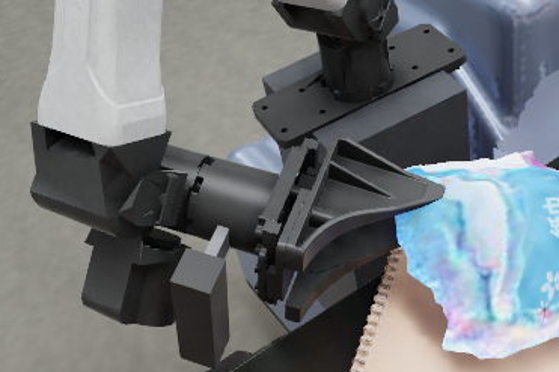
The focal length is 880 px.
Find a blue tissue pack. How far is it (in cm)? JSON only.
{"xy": [549, 274], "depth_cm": 54.3}
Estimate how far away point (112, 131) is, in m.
0.504
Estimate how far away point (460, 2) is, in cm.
89.3
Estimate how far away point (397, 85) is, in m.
0.809
